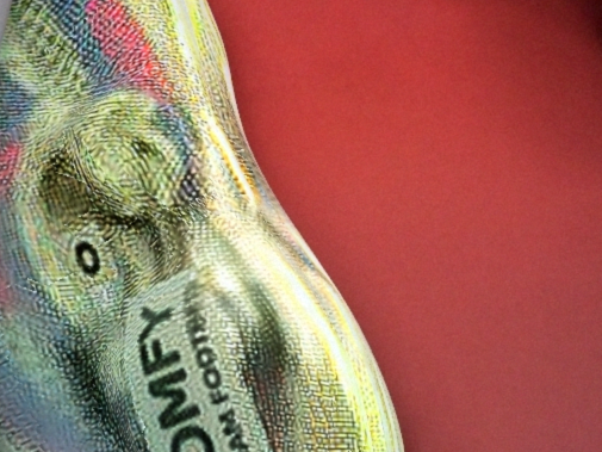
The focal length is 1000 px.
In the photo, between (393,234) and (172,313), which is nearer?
(172,313)

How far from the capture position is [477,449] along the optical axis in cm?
24.3

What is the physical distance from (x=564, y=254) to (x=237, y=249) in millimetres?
97

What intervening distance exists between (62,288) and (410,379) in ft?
0.29

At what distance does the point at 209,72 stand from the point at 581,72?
0.359 feet

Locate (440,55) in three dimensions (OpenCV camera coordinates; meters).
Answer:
(0.040, -0.048, 0.286)

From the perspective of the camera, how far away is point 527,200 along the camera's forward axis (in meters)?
0.27

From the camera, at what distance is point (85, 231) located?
0.23 meters

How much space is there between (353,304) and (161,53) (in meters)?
0.08

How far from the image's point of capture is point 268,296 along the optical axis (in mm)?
204

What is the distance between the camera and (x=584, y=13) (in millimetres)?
293

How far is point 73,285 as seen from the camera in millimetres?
223

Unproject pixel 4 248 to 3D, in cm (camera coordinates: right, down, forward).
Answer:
(-6.5, 0.5, 21.9)

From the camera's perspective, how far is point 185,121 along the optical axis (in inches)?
8.92

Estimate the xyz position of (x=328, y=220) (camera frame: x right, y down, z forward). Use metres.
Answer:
(0.007, -0.002, 0.265)

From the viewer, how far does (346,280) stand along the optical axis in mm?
259

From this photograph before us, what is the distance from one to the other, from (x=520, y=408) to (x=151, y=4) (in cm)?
13.5

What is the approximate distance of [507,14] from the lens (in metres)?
0.29

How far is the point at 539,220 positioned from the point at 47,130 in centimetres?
12.9
